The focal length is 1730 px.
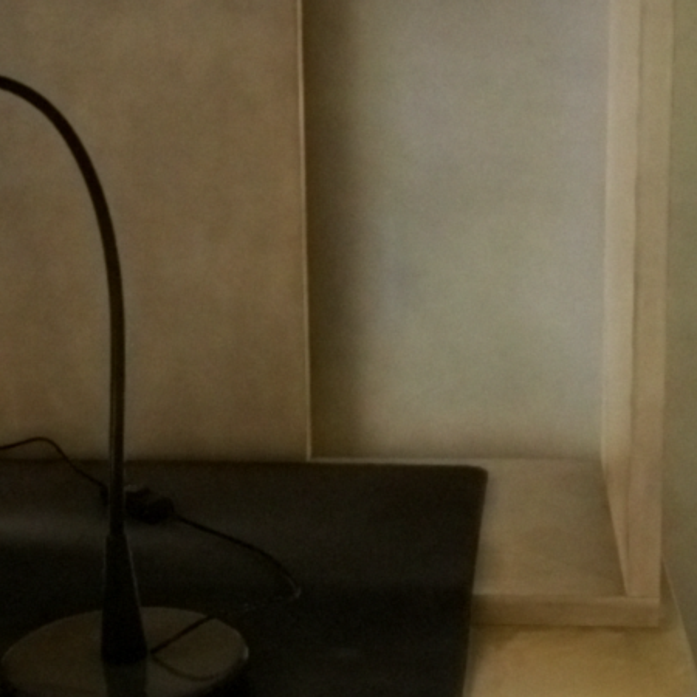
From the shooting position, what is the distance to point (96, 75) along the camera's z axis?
1098 mm

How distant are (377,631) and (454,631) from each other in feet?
0.130

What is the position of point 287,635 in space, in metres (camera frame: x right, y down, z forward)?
(-0.031, 0.148, 0.885)

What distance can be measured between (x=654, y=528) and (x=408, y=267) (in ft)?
1.087

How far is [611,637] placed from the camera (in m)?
0.898

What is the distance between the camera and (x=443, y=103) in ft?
3.744

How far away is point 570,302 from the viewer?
1166mm

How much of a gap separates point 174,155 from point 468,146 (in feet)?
0.640

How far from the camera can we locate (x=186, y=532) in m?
1.003

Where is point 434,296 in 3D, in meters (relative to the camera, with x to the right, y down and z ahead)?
(0.058, -0.035, 1.171)

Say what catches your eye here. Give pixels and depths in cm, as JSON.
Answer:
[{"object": "black gooseneck stand", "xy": [90, 669], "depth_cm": 80.6}]

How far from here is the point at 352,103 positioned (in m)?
1.145

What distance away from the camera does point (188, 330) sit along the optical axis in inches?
44.49

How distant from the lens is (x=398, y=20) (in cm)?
113.1
